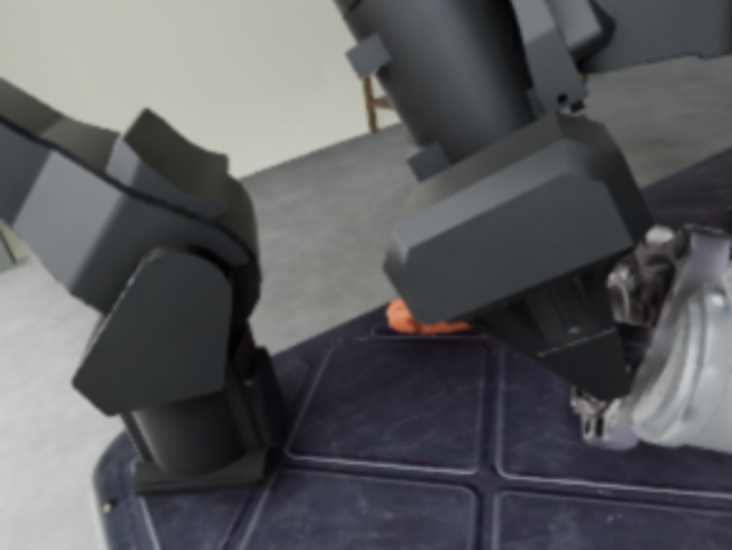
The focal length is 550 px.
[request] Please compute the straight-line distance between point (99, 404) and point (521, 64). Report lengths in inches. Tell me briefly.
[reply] Around 7.5 inches, point to point.
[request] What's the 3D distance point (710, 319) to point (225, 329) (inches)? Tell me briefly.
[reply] Estimated: 6.2 inches.
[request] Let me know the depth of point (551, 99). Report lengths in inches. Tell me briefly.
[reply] It's roughly 6.9 inches from the lens.
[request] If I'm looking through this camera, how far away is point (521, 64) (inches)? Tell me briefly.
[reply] It's 7.0 inches away.
